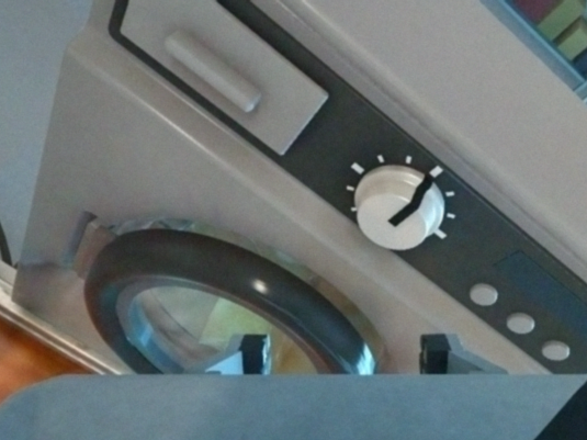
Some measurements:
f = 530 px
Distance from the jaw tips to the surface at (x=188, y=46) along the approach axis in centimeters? 7.3cm or so.
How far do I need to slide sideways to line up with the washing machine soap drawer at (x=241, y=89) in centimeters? Approximately 5.0cm to the left.
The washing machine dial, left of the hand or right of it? My answer: right.
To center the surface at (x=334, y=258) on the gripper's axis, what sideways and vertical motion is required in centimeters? 0.6cm to the left and 0.4cm up to line up with the surface at (x=334, y=258).
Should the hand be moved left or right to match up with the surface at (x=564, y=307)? Right, I think.
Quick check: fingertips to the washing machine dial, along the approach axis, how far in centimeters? I'd say 6.8cm.
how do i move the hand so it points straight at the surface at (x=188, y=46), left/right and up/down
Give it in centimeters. The offset is 7.4cm to the left and 12.1cm up.
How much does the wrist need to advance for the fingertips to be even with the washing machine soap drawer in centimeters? 7.4cm ahead.
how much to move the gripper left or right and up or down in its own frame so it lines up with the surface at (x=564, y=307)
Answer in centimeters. To line the gripper up with the surface at (x=564, y=307) in its own frame, it should move 12.9cm to the right and 2.0cm down.
